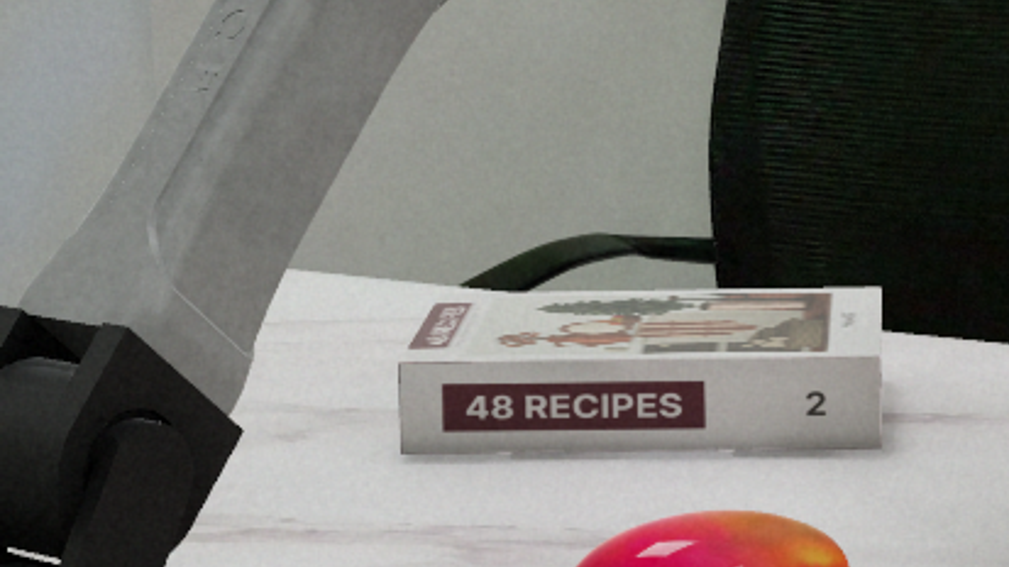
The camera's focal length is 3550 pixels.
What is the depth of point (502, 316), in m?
1.674
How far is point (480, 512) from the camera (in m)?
1.495
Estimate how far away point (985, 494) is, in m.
1.497
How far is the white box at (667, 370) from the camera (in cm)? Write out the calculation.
Physical size ~ 21.5 cm
Edges: (398, 373), (881, 368)
Size in the image = sqrt((881 - 398)**2 + (373 - 368)**2) = 483 px
Distance = focal length * physical size / size in the image = 3550 * 21.5 / 483 = 158.0 cm
